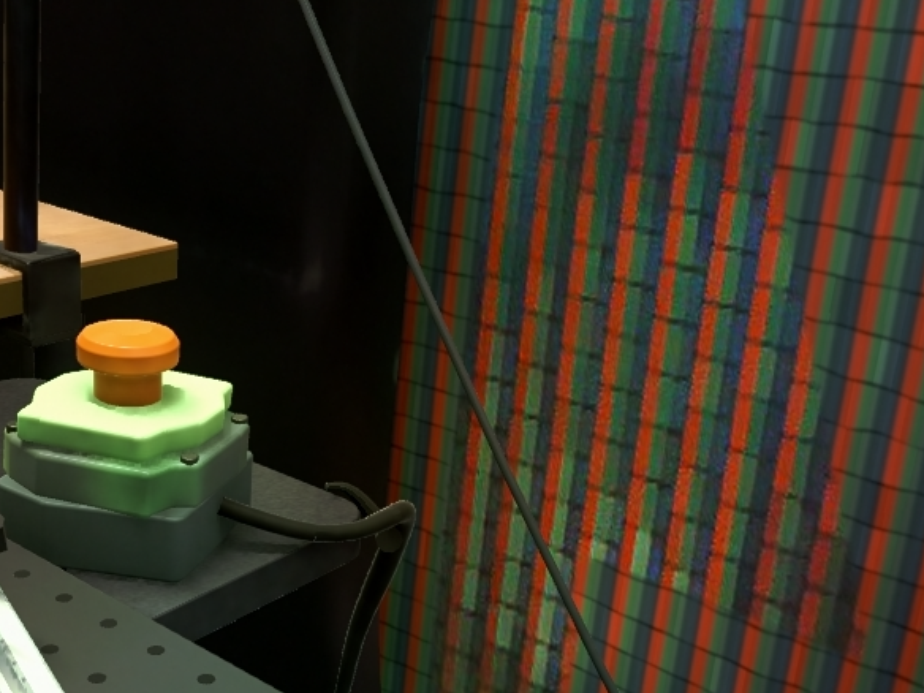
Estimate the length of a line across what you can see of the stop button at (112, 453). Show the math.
Actual size: about 9.8 cm
Edges: (36, 391), (221, 542)
Size in the image = sqrt((221 - 36)^2 + (542 - 391)^2) = 239 px
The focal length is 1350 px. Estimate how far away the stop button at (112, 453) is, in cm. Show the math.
Depth = focal length * actual size / size in the image = 1350 * 9.8 / 239 = 55.4 cm
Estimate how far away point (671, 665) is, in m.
1.109
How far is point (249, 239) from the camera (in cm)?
115.5
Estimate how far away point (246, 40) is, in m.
1.104
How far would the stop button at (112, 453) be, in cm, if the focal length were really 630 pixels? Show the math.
Depth = focal length * actual size / size in the image = 630 * 9.8 / 239 = 25.8 cm
